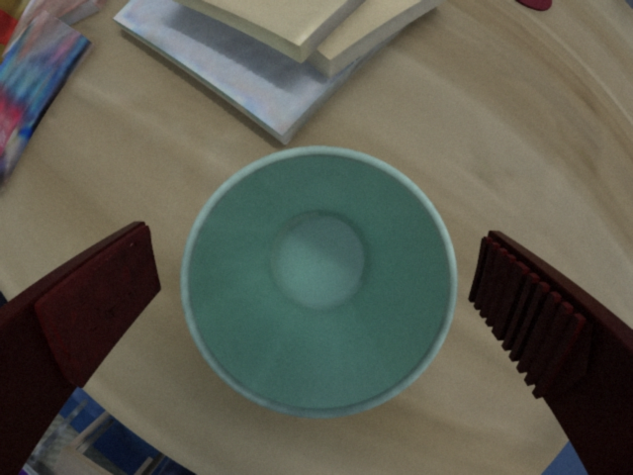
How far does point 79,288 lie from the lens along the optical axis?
0.046 m

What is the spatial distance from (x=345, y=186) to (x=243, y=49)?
0.423 ft

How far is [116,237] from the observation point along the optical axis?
0.208 ft

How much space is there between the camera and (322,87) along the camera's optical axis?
162 millimetres

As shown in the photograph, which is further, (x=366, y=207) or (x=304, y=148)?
(x=366, y=207)

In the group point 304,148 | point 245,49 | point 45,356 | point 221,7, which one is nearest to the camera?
point 45,356

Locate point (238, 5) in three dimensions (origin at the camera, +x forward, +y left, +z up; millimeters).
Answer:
(124, 42, 126)

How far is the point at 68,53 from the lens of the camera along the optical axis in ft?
0.534

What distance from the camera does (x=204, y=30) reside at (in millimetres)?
163

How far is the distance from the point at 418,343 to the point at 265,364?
5.2 cm

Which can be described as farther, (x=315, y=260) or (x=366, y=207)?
(x=315, y=260)

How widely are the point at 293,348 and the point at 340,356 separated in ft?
0.066

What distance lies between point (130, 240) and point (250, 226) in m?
0.058

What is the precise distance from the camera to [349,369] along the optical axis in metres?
0.100

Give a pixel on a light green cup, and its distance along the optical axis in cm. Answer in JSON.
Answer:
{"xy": [307, 324], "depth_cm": 15.0}

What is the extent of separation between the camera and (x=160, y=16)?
0.163 meters

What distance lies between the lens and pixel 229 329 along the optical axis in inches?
3.83

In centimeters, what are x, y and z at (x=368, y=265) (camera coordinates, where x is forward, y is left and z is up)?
(17.5, -3.1, -1.7)
